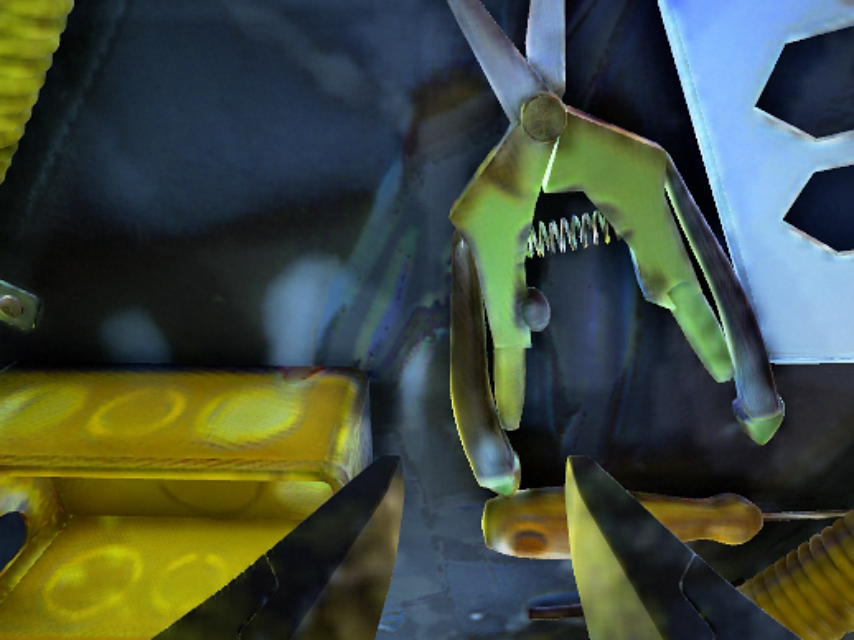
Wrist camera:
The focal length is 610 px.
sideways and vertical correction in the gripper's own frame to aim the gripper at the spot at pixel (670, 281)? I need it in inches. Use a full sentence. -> The sideways and vertical offset from the gripper's axis to the spot at pixel (670, 281) is 1.8 in to the right and 0.8 in up.
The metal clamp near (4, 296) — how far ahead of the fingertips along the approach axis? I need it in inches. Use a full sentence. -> In the gripper's forward direction, the gap from the tips to the metal clamp near (4, 296) measures 2.2 in.
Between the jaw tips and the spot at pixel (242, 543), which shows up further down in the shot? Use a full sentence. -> In the shot, the spot at pixel (242, 543) appears further down.
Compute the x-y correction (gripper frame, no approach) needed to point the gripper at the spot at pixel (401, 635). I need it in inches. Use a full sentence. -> To line the gripper up with the spot at pixel (401, 635) in its own frame, it should move 1.3 in to the left and 5.3 in down.
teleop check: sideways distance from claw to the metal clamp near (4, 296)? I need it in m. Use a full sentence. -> Measured left/right from the fingertips, the metal clamp near (4, 296) sits 0.130 m to the left.
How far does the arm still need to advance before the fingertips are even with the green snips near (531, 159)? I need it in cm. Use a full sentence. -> Measured along the approach axis, the fingertips are short of the green snips near (531, 159) by 4.3 cm.
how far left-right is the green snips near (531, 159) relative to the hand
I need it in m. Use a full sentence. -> The side offset from the fingertips to the green snips near (531, 159) works out to 0.010 m to the right.
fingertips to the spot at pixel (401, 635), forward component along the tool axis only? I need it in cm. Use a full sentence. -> In the pointing direction, the distance still to close between the jaws and the spot at pixel (401, 635) is 5.5 cm.
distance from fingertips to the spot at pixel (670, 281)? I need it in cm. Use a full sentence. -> Measured at the fingertips, my distance to the spot at pixel (670, 281) is 6.5 cm.
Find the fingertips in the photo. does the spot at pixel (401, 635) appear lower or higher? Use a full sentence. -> In the photo, the spot at pixel (401, 635) appears lower than the fingertips.
